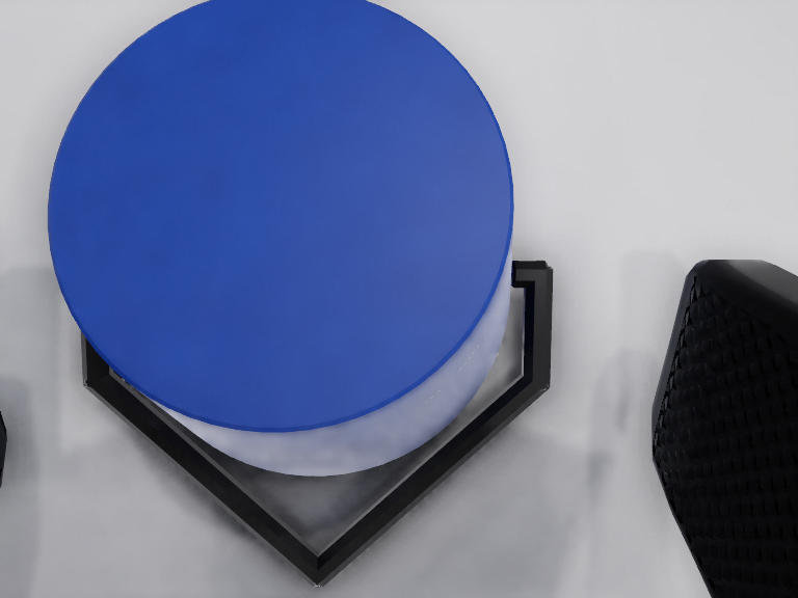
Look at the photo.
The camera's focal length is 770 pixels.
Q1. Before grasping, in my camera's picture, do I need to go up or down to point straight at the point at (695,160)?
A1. Up in the wrist-cam view.

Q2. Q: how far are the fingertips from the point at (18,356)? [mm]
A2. About 41 mm from the point at (18,356).

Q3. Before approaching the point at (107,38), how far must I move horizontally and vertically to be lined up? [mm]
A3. I'd say 29 mm to the left and 27 mm up.

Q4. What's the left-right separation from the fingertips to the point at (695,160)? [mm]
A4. Probably 43 mm to the right.

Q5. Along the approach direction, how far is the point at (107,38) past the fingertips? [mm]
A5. Close to 33 mm.

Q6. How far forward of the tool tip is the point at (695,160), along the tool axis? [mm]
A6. Around 25 mm to go.

